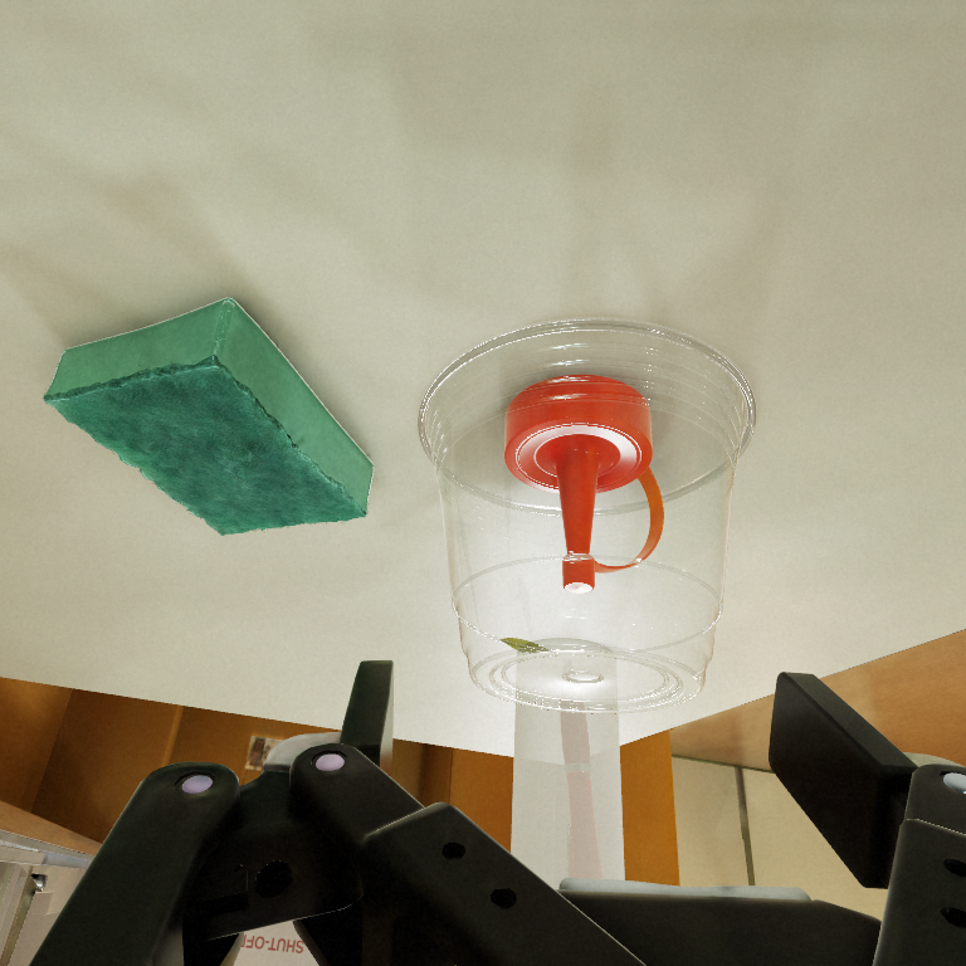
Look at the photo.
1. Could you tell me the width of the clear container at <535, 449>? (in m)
Just about 0.073 metres.
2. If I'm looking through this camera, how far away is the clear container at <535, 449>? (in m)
I'd say 0.172 metres.
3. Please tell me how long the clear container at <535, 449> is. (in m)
Probably 0.104 metres.
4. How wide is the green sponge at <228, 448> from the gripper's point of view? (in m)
Roughly 0.088 metres.
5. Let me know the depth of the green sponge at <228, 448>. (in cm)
Roughly 20.6 centimetres from the viewpoint.
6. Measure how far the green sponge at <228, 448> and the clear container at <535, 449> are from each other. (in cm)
roughly 8.8 centimetres
